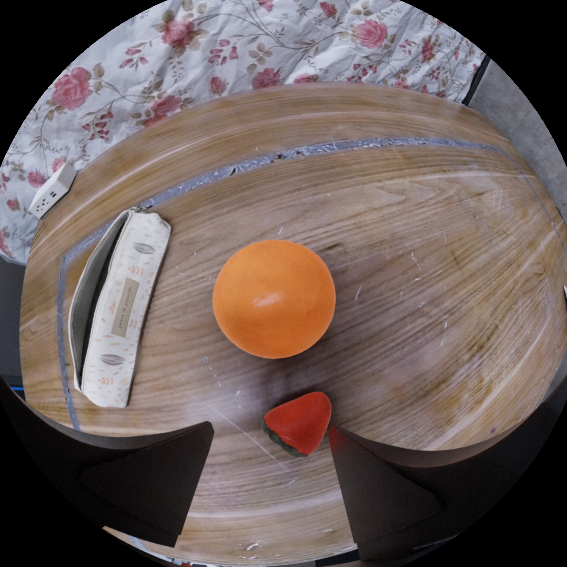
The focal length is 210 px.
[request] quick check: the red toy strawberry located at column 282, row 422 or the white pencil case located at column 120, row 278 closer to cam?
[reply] the red toy strawberry
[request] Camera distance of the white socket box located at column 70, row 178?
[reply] around 25.1 cm
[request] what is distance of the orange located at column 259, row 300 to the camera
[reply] around 9.6 cm
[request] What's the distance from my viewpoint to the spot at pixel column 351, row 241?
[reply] around 18.4 cm
